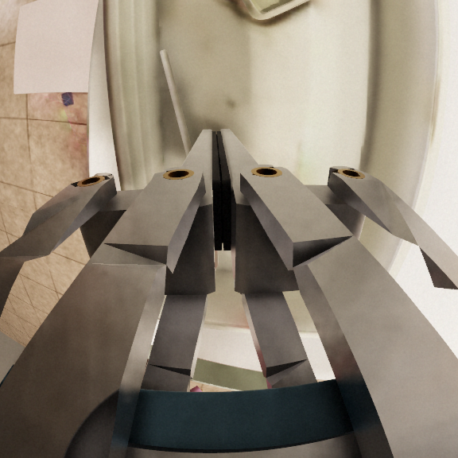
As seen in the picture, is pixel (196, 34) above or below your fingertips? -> above
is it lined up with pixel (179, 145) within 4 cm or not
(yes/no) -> yes
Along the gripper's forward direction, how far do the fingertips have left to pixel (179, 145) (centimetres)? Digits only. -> 1.2
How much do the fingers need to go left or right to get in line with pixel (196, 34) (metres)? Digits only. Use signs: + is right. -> -0.010
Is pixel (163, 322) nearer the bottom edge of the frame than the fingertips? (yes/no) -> yes
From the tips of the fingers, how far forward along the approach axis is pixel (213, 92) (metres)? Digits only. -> 0.008
